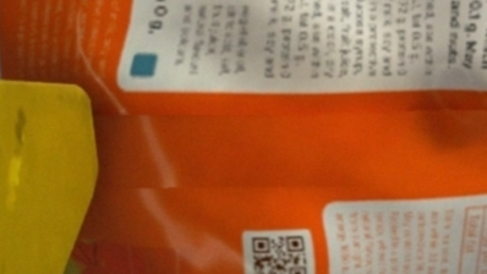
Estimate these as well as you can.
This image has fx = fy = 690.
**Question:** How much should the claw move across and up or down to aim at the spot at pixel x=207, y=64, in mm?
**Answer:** Left by 35 mm, up by 4 mm.

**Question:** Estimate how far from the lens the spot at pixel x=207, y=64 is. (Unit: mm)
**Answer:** About 107 mm.

